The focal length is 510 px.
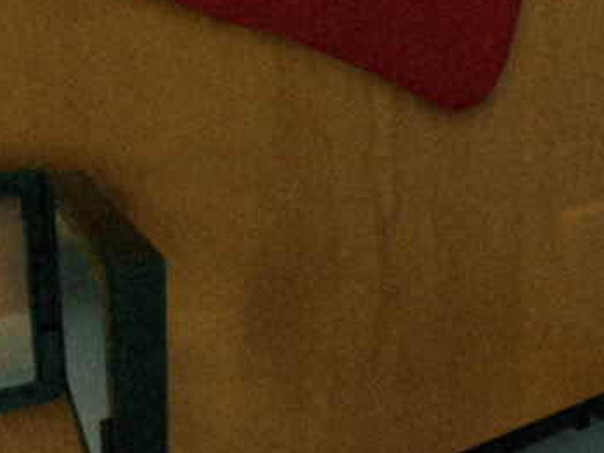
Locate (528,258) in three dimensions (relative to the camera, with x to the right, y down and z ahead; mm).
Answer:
(105, 13, 252)

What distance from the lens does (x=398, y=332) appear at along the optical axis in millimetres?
224

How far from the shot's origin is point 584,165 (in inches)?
10.09

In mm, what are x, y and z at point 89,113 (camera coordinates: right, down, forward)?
(-64, -35, 147)

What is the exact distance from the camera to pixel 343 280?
0.205 m

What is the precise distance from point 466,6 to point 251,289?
0.137 metres

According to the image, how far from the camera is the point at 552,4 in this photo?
22.4cm

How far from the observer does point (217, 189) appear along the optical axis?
171 mm

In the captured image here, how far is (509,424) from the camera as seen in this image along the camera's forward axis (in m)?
0.271

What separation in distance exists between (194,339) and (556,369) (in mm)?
196

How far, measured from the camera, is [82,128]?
0.147m

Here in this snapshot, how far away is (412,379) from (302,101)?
0.432 ft

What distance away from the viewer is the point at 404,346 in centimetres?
22.7

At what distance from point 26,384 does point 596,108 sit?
0.264m
